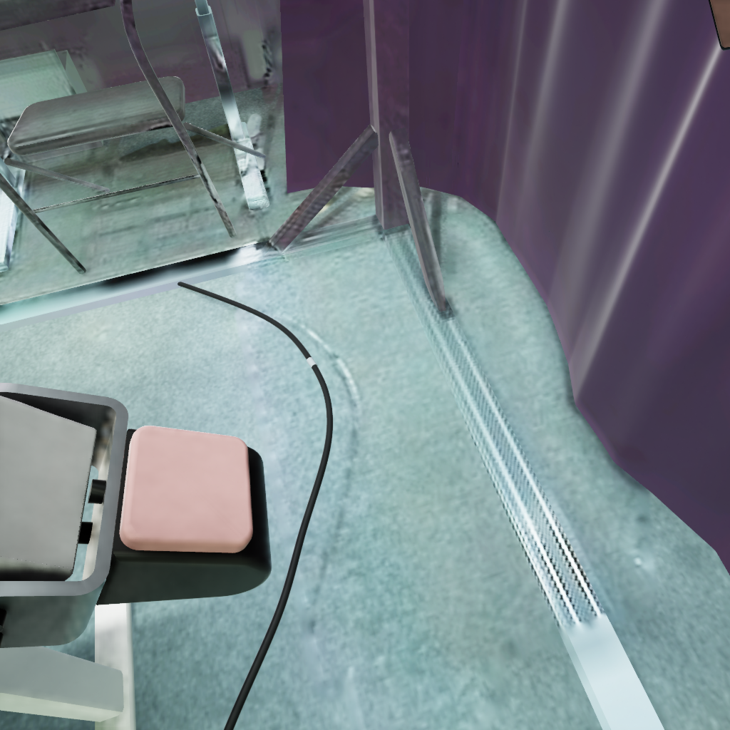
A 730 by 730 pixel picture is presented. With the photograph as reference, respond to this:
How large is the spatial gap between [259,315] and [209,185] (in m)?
0.389

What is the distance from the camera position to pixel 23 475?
81 millimetres

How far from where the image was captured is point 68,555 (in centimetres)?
7.9

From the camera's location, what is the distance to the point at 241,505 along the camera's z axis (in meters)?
0.091

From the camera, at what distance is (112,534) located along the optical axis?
81 millimetres

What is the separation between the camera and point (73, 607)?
0.076m

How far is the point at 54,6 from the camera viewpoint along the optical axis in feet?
3.309

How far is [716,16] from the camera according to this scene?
0.132m

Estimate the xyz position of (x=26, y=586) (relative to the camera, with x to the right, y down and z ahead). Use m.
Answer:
(-0.045, 0.029, 0.071)

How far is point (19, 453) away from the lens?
0.082 meters

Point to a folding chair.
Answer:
(131, 99)

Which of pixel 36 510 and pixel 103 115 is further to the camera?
pixel 103 115

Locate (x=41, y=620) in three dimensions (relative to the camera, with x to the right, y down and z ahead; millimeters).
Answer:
(-46, 37, 77)

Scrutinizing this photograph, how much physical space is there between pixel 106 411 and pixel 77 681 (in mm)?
913

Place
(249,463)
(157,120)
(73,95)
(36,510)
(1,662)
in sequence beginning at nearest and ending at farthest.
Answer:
(36,510) → (249,463) → (1,662) → (157,120) → (73,95)

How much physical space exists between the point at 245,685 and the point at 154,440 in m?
0.868

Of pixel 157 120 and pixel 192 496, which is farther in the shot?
pixel 157 120
